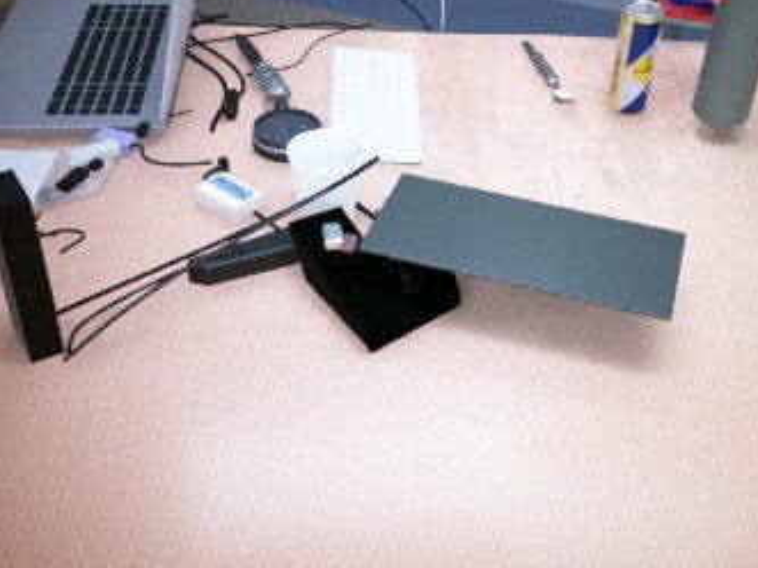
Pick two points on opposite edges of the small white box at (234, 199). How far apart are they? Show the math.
True size ≈ 6.3 cm
Endpoints: (204, 183), (252, 210)
Apparent size = sqrt((252 - 204)^2 + (210 - 183)^2) = 55 px
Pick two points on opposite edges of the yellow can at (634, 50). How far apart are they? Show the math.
True size ≈ 14.9 cm
Endpoints: (622, 116), (645, 0)
Apparent size = sqrt((645 - 622)^2 + (116 - 0)^2) = 118 px
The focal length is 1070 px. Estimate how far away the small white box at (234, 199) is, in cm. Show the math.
Depth = focal length * true size / apparent size = 1070 * 6.3 / 55 = 122.6 cm
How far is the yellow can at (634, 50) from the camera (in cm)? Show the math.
Depth = focal length * true size / apparent size = 1070 * 14.9 / 118 = 135.1 cm
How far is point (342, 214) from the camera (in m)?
1.092
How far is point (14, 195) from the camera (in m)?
0.883
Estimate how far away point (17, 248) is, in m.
0.896
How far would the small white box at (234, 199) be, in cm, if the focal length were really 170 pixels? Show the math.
Depth = focal length * true size / apparent size = 170 * 6.3 / 55 = 19.5 cm
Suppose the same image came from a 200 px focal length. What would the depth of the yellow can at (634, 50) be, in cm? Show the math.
Depth = focal length * true size / apparent size = 200 * 14.9 / 118 = 25.3 cm
